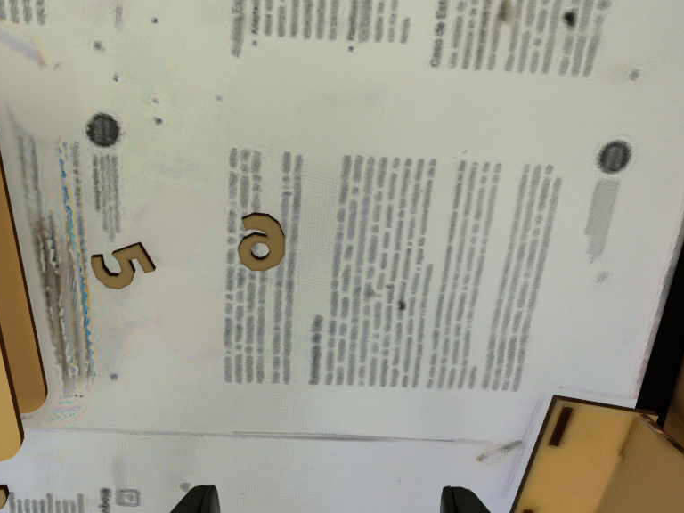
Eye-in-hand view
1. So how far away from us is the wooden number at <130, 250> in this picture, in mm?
about 188 millimetres
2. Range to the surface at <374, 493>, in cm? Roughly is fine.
about 23 centimetres
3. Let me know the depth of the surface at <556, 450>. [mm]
about 222 millimetres
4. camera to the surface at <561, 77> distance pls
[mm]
about 183 millimetres
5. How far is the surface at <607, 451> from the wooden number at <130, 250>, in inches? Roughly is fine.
about 6 inches
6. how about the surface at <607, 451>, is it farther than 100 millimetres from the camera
yes
